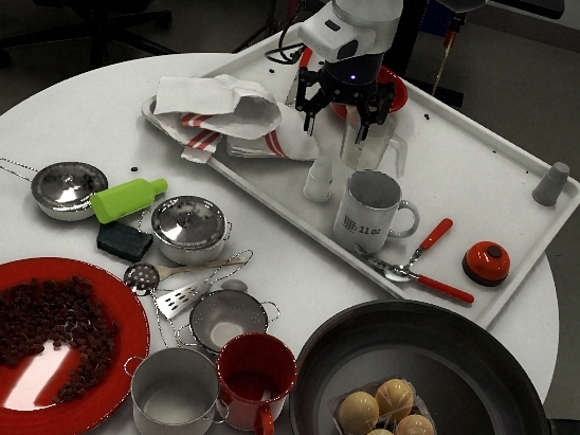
distance camera the egg carton at (375, 423)
Report lengths in inches. No need to be exact. Digits only.

29

Can you measure the spot at pixel (291, 278) to the egg carton at (375, 423) in inches? No need to be exact. Digits only.

11

How far is the small steel spatula at (196, 289) to the small white bottle at (322, 183) in inches? No need to be exact. Digits only.

10

The small steel spatula at (196, 289) is it farther from camera than the spot at pixel (234, 87)? Return a boolean.

False

